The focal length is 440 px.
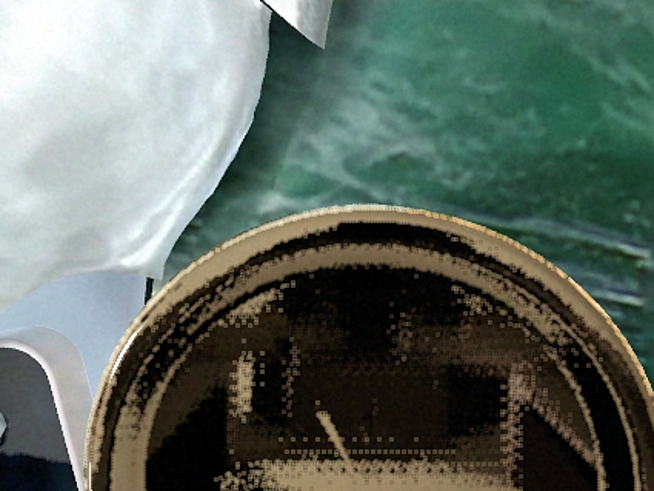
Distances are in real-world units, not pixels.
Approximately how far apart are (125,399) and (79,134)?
4.1 centimetres

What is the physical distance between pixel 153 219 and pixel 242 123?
30 mm

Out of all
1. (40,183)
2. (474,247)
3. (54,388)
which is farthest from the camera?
(54,388)

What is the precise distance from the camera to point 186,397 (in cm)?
5.5

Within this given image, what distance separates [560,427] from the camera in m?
0.05

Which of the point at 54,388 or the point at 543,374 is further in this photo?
the point at 54,388

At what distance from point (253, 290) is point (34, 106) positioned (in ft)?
0.14

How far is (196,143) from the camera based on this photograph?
0.08 metres

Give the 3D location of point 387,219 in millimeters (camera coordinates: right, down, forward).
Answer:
(7, -3, 50)

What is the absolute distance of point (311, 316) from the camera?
5.4 centimetres

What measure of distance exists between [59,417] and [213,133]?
7.3cm

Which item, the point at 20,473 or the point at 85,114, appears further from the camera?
the point at 20,473

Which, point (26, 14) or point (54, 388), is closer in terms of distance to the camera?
point (26, 14)

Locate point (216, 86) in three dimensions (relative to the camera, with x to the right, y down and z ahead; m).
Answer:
(-0.022, -0.031, 0.087)

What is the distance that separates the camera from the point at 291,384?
0.179ft

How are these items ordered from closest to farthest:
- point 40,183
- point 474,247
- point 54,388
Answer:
point 474,247, point 40,183, point 54,388

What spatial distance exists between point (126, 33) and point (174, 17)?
0.036 ft

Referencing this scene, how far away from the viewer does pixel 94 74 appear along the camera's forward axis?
6.4 centimetres

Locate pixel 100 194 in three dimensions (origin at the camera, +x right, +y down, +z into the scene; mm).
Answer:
(-41, -9, 79)

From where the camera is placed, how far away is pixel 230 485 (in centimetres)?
5.6

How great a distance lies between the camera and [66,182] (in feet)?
0.24

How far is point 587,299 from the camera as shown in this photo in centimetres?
5.0

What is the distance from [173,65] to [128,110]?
0.039 ft
